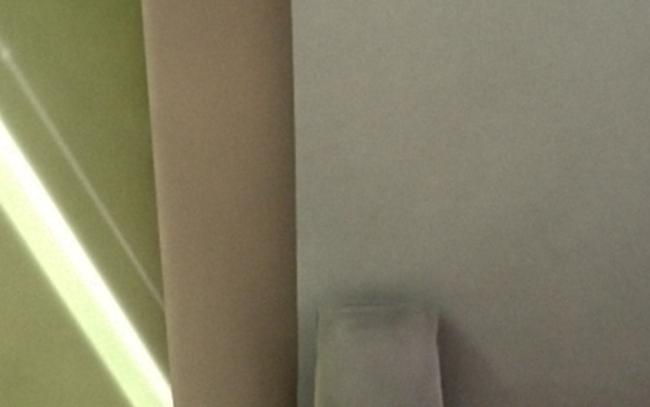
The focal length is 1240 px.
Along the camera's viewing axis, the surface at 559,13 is 3.0 inches out.
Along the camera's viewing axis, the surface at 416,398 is 3.3 inches out.
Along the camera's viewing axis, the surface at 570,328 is 3.5 inches out.
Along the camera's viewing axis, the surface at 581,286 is 3.4 inches out.
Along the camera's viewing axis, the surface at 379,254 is 3.4 inches out.
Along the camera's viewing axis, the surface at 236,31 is 3.7 inches out.
